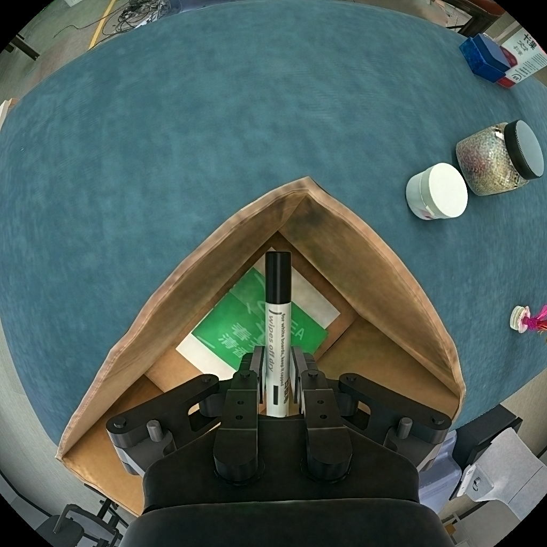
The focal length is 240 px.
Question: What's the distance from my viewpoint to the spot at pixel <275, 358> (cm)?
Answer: 14.3 cm

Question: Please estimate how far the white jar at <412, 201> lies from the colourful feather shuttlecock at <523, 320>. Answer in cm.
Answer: 28.3 cm

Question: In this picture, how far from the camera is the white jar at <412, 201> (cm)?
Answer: 21.2 cm

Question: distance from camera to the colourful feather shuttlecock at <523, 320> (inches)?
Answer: 8.8 in

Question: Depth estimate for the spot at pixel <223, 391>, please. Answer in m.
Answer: 0.103 m

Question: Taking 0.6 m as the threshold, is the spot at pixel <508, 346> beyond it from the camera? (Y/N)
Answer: N

